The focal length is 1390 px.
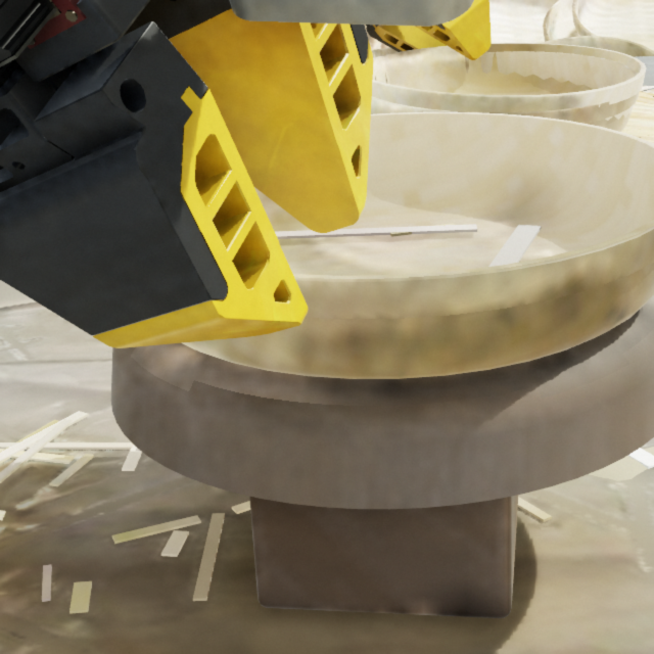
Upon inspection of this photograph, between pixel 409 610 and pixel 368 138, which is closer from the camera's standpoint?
pixel 368 138

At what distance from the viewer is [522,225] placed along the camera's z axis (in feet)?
1.341

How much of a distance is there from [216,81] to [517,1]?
105.5cm

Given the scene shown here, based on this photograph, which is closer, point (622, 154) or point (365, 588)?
point (365, 588)

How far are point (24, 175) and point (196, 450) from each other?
0.315ft

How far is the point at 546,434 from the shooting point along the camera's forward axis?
1.048 ft

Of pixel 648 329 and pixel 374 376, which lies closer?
pixel 374 376

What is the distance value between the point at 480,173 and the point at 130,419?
147 mm

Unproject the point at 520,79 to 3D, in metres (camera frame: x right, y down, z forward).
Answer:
(0.119, -0.153, 0.857)

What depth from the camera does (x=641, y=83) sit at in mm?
757

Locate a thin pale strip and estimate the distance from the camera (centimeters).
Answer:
(418,230), 40.9 centimeters

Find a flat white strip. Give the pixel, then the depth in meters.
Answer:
[520, 244], 0.392 meters

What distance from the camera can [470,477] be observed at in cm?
31.6

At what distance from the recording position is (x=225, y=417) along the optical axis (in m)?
0.325

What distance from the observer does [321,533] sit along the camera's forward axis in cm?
36.2

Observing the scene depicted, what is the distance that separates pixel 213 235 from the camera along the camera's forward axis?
25.7 centimetres

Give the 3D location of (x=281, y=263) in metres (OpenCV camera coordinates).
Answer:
(-0.009, -0.013, 0.281)

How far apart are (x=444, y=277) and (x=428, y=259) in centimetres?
9.6

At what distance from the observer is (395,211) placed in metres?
0.438
